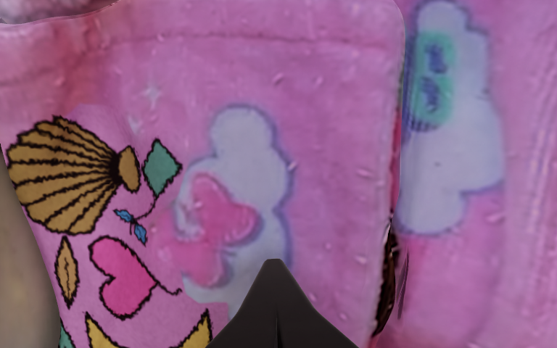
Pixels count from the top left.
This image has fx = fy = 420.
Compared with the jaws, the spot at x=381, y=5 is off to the right.
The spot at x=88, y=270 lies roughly eight centimetres from the fingertips.
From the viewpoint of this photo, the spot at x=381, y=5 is eleven centimetres away.
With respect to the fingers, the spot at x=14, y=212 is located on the left.
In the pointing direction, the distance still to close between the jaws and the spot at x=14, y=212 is four centimetres.
